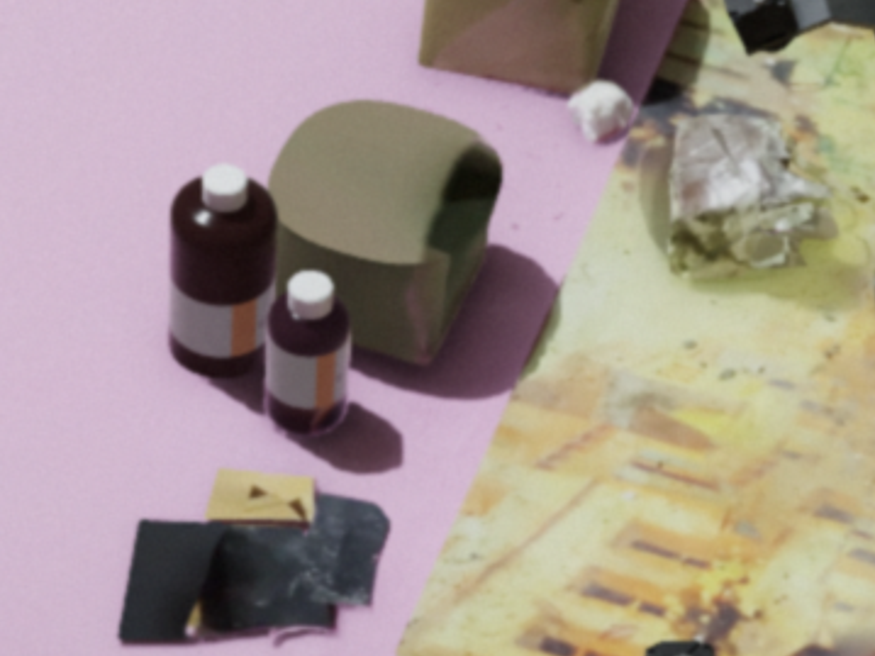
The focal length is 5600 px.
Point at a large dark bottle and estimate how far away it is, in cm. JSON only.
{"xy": [225, 206], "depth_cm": 236.2}
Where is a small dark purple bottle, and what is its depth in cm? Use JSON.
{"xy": [305, 369], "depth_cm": 236.7}
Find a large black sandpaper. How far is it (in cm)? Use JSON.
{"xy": [232, 584], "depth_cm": 234.1}
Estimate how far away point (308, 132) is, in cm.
243.5
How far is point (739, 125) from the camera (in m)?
2.481
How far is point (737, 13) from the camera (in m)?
2.372
